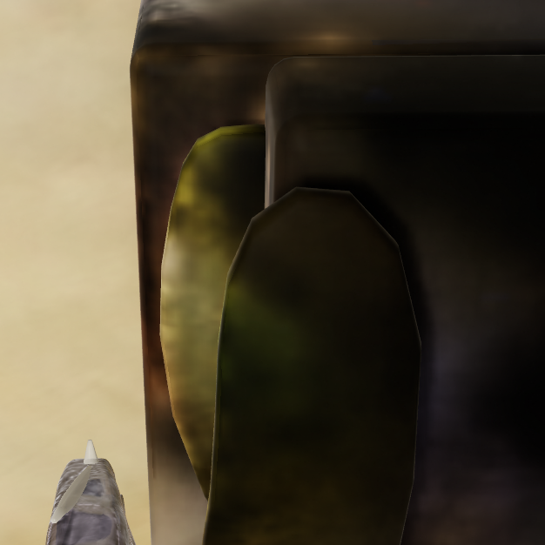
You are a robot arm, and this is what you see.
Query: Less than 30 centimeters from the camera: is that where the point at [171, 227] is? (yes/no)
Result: Yes.
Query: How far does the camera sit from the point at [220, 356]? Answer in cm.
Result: 13.9 centimeters from the camera.
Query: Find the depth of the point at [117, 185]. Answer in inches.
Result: The depth is 10.7 inches.
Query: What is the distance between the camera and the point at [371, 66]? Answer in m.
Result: Around 0.152 meters.
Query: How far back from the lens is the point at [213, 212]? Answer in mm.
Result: The camera is 161 millimeters from the point at [213, 212].
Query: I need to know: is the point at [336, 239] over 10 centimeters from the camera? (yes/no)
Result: Yes.
